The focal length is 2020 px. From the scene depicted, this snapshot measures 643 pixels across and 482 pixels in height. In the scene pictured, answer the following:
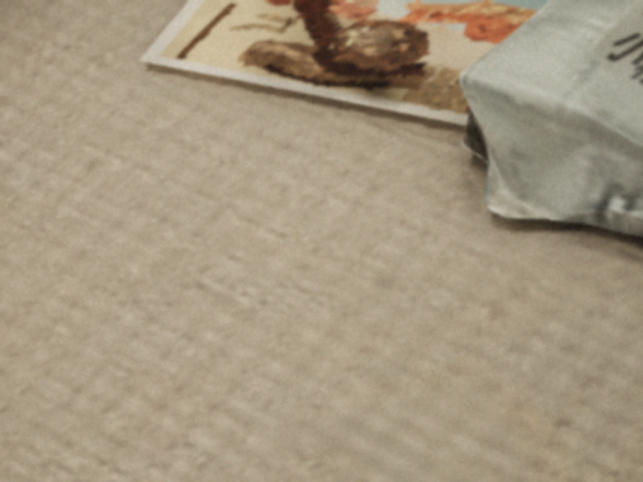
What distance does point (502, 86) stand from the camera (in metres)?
0.578

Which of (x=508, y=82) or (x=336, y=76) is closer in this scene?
(x=508, y=82)

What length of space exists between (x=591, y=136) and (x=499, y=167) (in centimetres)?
3.4

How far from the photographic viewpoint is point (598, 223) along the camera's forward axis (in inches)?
22.57

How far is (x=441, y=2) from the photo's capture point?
66.1 cm

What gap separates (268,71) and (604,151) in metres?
0.126

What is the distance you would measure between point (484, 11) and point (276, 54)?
0.228 feet

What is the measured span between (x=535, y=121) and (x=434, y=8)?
0.321 feet

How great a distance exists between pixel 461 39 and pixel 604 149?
9.5cm

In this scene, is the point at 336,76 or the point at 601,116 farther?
the point at 336,76

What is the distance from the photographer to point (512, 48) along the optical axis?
1.929ft

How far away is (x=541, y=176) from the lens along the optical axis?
0.578 meters

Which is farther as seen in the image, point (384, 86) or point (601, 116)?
point (384, 86)

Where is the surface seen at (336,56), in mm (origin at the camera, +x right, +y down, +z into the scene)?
(5, -59, 644)

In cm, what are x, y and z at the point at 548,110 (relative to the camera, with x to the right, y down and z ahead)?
(6.4, -3.7, 57.1)

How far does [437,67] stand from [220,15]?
0.257 ft

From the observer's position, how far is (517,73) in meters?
0.580

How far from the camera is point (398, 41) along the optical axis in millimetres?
647

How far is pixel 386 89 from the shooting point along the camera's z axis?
62.9cm

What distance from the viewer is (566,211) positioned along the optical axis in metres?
0.574

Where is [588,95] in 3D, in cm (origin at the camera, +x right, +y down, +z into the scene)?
(7.5, -4.1, 57.0)
